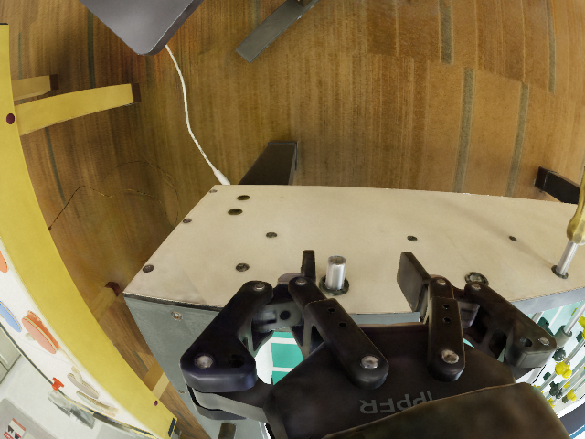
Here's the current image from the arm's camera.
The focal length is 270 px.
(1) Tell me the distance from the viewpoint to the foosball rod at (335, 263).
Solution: Estimated at 21.5 centimetres.
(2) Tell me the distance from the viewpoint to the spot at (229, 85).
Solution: Estimated at 89.4 centimetres.
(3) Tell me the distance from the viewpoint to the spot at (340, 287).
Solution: Estimated at 22.3 centimetres.
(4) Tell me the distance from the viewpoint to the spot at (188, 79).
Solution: Estimated at 88.4 centimetres.
